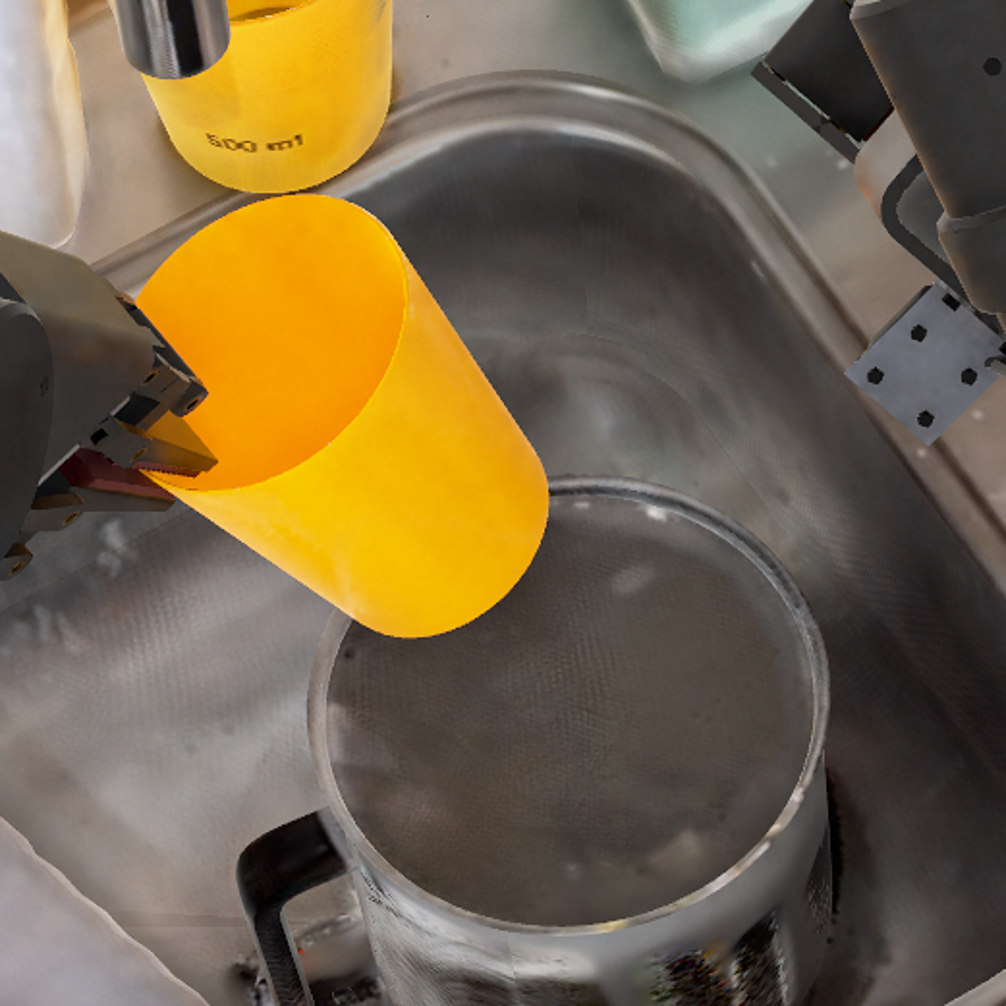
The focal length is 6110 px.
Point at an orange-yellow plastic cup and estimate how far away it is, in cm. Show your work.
Location: (319, 477)
Endpoints: (190, 239), (449, 629)
Size in the image = √((449 - 190)² + (629 - 239)²) = 468 px
True size ≈ 12.9 cm
Depth = focal length · true size / size in the image = 6110 · 12.9 / 468 = 168.4 cm
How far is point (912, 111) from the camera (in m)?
1.209
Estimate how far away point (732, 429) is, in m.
1.884
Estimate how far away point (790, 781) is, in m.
1.696
